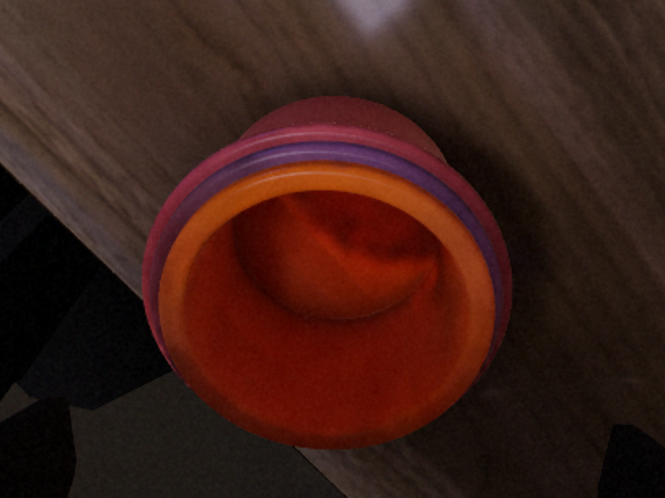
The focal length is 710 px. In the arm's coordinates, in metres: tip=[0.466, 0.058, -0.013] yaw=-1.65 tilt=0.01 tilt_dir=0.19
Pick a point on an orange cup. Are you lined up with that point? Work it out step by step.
Orange cup: pixel (385, 331)
Going straight down, the gripper lands at: (351, 251)
Gap right in the image ≈ 0.008 m
Gap up in the image ≈ -0.016 m
Image right, in the arm's axes = (cos(yaw), sin(yaw)) = (cos(-1.65), sin(-1.65)) = (-0.079, -0.997)
Image up, in the arm's axes = (-sin(yaw), cos(yaw)) = (0.997, -0.079)
Move = gap right × image right + gap up × image up = 0.008 × (-0.079, -0.997) + (-0.016) × (0.997, -0.079) = (-0.017, -0.007) m
New position = tip + move = (0.466, 0.058) + (-0.017, -0.007) = (0.449, 0.051) m
Distance to move = √((-0.017)² + (-0.007)²) = 0.018 m
Lined up (within 0.02 m)? 0.018 < 0.02, so yes
